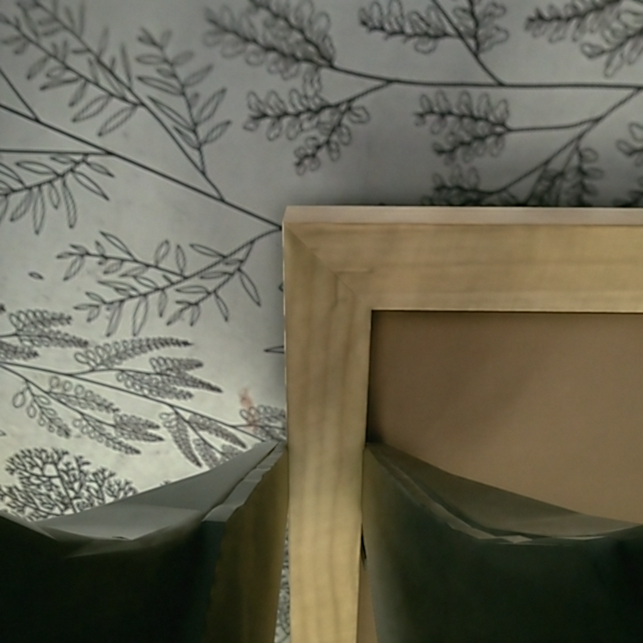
Query: Checking: how far is the spot at pixel (x=362, y=598) from my camera right now, in cm? Round it. Answer in a sentence.
Result: The distance from the camera to the spot at pixel (x=362, y=598) is 12 centimetres.
Query: Where along the depth axis is the spot at pixel (x=399, y=274), counting from the camera, in cm? Round it. Answer in a sentence.
Result: From where the picture was taken, the spot at pixel (x=399, y=274) is about 9 centimetres away.
Query: Is the spot at pixel (x=407, y=164) in excess of 30 centimetres from the lens? Write 1 for yes and 0 for no.
Result: 0
Query: The spot at pixel (x=257, y=196) — depth, in cm? Round it. Answer in a sentence.
Result: Along the camera's viewing axis, the spot at pixel (x=257, y=196) is 11 centimetres out.
Query: How far is the spot at pixel (x=454, y=154) from me, looking through this camera, in cm? Round it. Answer in a sentence.
Result: From the viewpoint of this photo, the spot at pixel (x=454, y=154) is 11 centimetres away.
